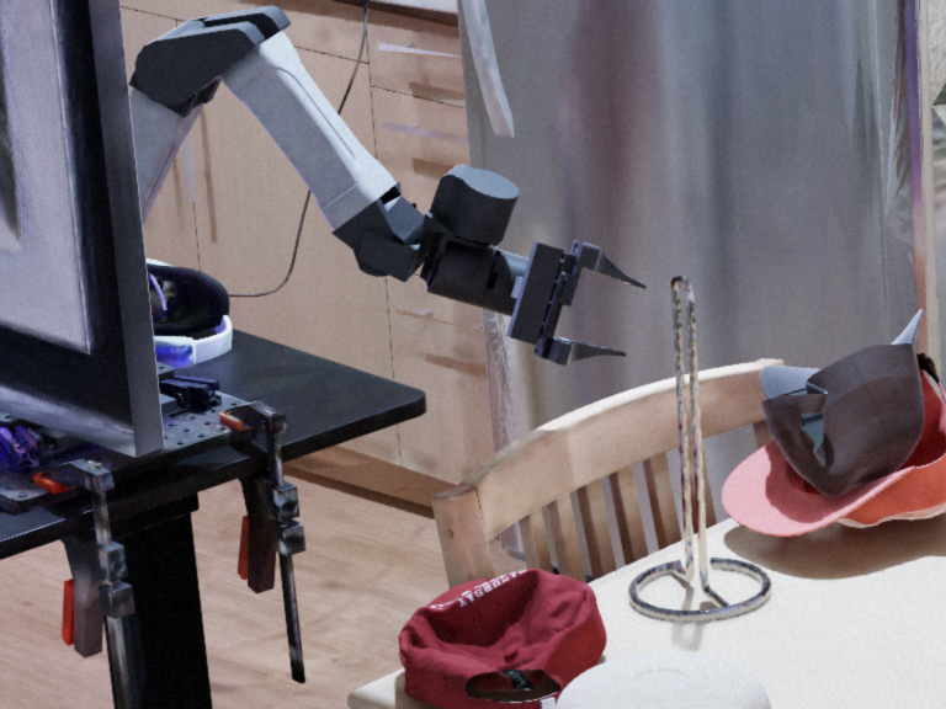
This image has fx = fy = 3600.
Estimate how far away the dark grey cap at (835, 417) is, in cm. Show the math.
Physical size ≈ 15.2 cm
Opposite edges: (776, 440), (922, 386)
Apparent size = √((922 - 776)² + (440 - 386)²) = 156 px
Distance from the camera = focal length · physical size / apparent size = 3600 · 15.2 / 156 = 350.8 cm
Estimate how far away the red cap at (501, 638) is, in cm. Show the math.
Physical size ≈ 18.3 cm
Opposite edges: (398, 638), (607, 638)
Apparent size = 607 - 398 = 209 px
Distance from the camera = focal length · physical size / apparent size = 3600 · 18.3 / 209 = 315.2 cm
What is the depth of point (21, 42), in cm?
195.2
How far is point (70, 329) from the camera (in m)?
1.990
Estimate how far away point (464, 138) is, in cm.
531.0
